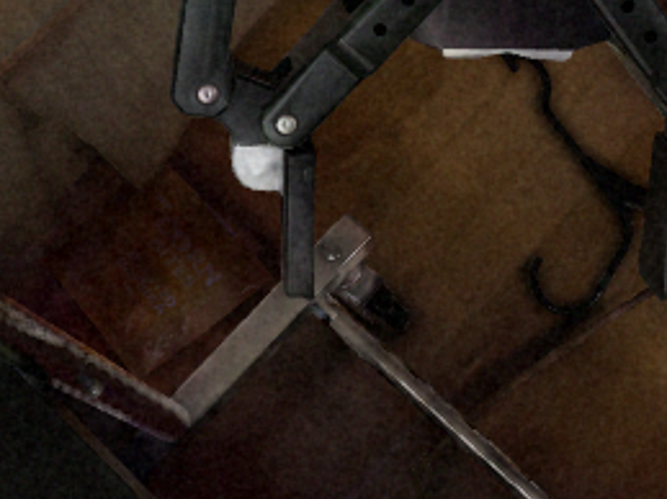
proximity winner point (x=279, y=140) vs point (x=382, y=196) = point (x=279, y=140)
depth at point (x=565, y=366) (millimeters) = 1102
point (x=539, y=183) distance from viewpoint (millimeters) = 1135
point (x=155, y=65) z-depth (millimeters) = 1062
measured depth of point (x=457, y=204) (millimeters) = 1137
